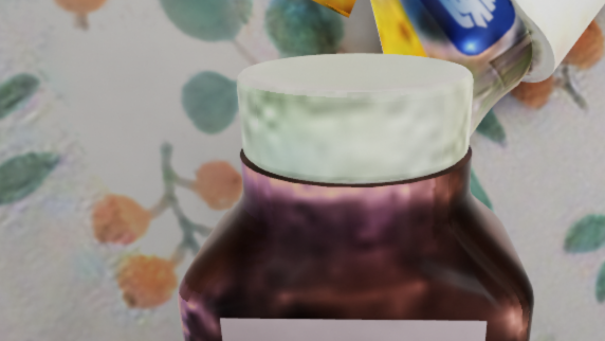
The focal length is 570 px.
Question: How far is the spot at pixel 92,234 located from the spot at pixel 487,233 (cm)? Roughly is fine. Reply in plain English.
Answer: I'd say 16cm.

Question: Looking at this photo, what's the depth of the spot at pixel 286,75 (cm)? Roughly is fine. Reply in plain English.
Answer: Depth: 9cm.

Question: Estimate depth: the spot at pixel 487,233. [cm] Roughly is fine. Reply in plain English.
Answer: Depth: 10cm.

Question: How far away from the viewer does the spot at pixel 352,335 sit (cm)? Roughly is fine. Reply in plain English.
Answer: 9cm, roughly.

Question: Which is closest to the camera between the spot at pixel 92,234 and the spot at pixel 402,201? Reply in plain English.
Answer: the spot at pixel 402,201

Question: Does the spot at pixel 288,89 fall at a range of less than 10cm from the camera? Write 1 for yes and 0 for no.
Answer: 1

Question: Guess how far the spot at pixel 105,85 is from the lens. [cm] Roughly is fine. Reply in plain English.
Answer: I'd estimate 22cm.

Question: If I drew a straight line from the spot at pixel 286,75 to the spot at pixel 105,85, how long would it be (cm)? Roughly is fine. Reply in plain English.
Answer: Looks like 14cm.

